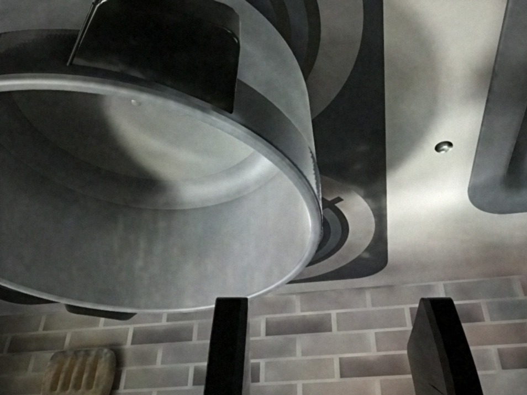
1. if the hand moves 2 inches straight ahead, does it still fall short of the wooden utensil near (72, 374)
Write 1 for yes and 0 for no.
1
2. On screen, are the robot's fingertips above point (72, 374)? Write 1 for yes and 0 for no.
1
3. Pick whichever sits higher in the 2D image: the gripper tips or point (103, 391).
the gripper tips
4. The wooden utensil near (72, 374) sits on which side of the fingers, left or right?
left
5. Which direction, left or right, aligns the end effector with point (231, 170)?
left
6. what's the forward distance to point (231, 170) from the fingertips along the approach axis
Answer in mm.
101 millimeters
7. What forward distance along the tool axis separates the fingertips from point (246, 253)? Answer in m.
0.066 meters
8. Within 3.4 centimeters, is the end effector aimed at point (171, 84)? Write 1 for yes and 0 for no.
0
